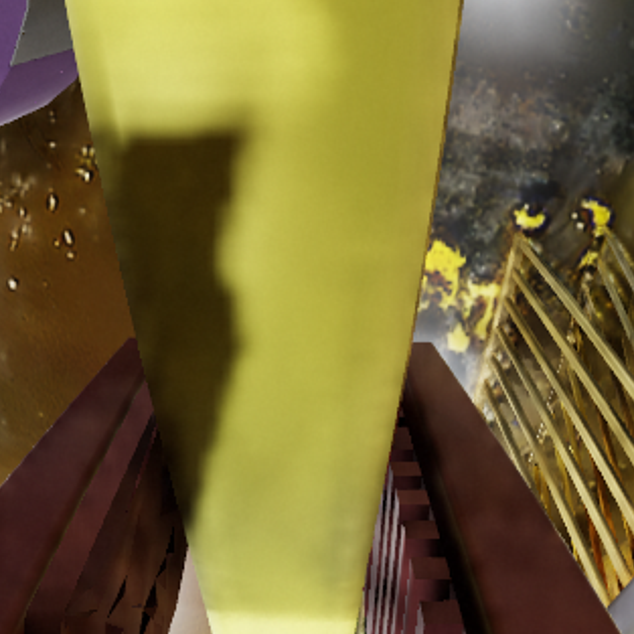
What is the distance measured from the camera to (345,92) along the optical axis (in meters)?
0.032

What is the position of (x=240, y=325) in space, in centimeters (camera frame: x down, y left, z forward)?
(0.0, 0.4, 4.2)

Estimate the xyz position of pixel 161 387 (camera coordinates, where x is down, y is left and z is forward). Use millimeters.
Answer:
(4, 10, 46)

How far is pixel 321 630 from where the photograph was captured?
0.252 ft

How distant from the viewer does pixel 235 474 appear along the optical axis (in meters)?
0.053

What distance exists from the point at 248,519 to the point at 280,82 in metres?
0.038

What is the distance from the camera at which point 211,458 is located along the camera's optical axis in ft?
0.170

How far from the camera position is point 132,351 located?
0.231 feet

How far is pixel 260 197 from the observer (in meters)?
0.036

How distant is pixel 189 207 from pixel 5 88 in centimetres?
102.0

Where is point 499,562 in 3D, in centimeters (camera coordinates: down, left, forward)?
(1.3, -1.0, 3.9)

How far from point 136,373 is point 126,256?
0.028 metres

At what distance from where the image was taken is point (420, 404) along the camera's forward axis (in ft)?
0.197

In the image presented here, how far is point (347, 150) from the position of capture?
0.111ft

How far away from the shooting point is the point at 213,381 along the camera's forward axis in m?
0.046

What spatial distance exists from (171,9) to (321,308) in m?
0.018
